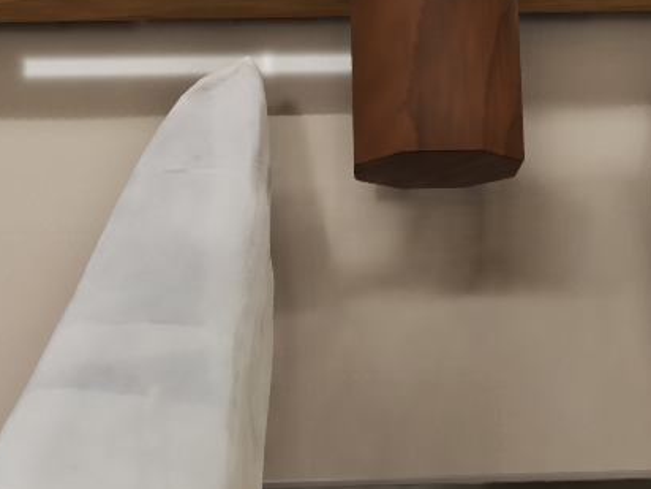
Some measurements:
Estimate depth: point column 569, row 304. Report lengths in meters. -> It's 0.143 m away.
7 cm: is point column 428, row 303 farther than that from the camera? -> Yes.
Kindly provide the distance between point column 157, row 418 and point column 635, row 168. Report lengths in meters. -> The distance is about 0.078 m.
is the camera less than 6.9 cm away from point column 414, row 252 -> No.
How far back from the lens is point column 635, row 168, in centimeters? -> Looks like 14.5 cm.
